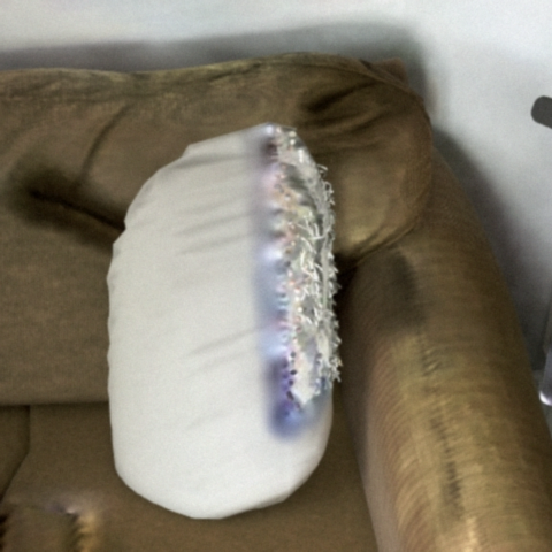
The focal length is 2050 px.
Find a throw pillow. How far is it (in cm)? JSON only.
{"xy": [217, 298], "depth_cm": 248.0}
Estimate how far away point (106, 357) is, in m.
2.625
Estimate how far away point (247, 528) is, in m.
2.500
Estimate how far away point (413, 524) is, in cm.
229.2
